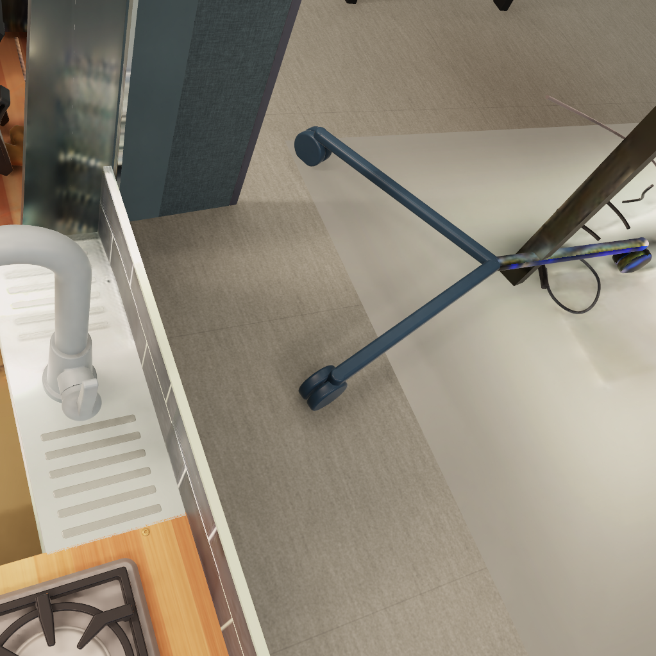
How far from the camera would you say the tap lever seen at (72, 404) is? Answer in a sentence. It's 1.9 feet away.
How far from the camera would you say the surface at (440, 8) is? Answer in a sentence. It's 7.6 feet away.
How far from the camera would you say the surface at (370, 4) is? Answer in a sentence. It's 7.2 feet away.
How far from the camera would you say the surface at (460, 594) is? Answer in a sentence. It's 4.1 feet away.
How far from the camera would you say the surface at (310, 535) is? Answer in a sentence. It's 4.0 feet away.
